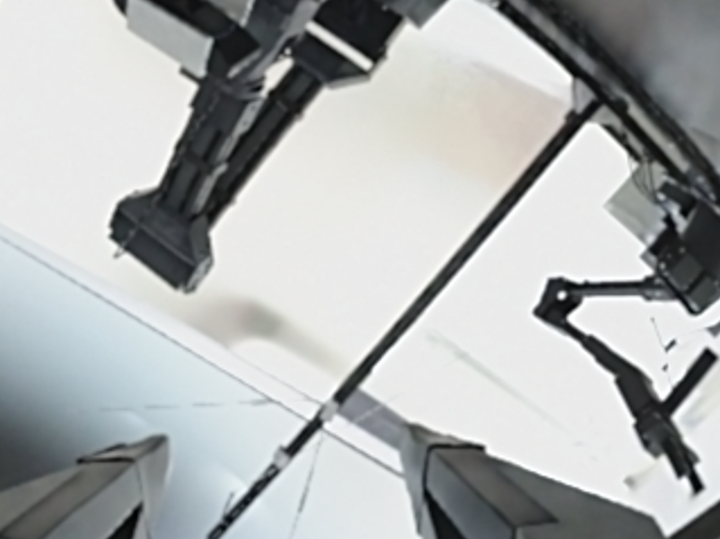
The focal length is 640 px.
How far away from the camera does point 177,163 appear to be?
0.522 meters

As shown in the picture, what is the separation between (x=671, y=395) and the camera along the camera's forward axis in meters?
0.666

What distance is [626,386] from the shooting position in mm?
721

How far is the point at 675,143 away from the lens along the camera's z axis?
67.1cm

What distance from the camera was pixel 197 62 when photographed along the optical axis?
1.114 ft

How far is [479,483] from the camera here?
109mm

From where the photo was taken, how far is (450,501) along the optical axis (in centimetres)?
11.9

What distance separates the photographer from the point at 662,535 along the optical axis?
86 mm

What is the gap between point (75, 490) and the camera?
0.103 m
